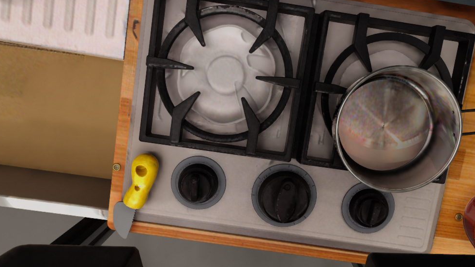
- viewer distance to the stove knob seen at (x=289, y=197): 28.5 centimetres
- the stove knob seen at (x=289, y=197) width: 4.9 centimetres
